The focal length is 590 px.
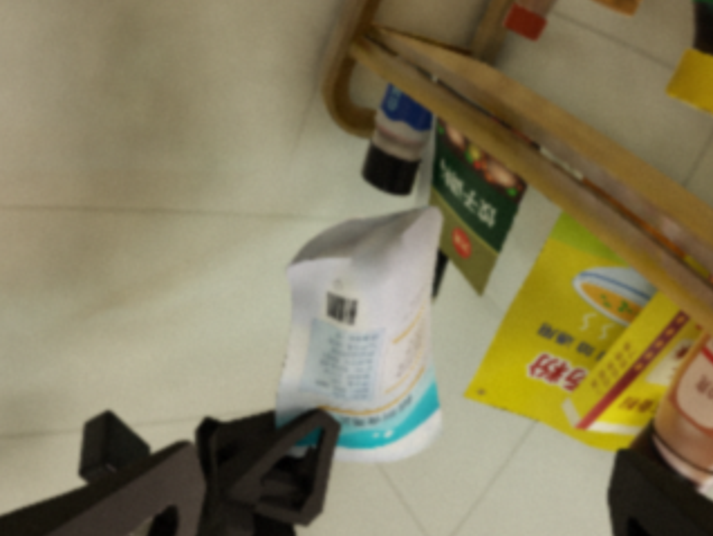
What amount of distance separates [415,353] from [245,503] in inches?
5.18

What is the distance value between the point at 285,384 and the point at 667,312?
19.4 centimetres

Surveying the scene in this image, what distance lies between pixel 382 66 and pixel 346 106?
6.7 centimetres

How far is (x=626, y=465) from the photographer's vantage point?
0.328ft

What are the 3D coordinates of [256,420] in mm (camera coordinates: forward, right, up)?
(328, -59, -87)

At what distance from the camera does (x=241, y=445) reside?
1.080 feet

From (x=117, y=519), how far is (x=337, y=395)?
0.671 ft

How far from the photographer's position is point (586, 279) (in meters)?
0.301

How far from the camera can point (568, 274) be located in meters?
0.308

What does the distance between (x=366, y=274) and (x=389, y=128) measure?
0.215 metres

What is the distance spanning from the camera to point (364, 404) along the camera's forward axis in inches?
11.61

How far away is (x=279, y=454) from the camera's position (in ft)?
1.018

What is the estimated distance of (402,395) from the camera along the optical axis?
1.017 ft

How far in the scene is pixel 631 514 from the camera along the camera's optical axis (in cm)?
9.5

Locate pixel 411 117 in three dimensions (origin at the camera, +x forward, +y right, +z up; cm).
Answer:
(41.0, 3.8, 10.8)

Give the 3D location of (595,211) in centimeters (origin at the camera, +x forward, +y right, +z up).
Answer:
(24.7, 10.7, 2.6)

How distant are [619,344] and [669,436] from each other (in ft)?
0.196

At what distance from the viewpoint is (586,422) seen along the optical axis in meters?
0.301
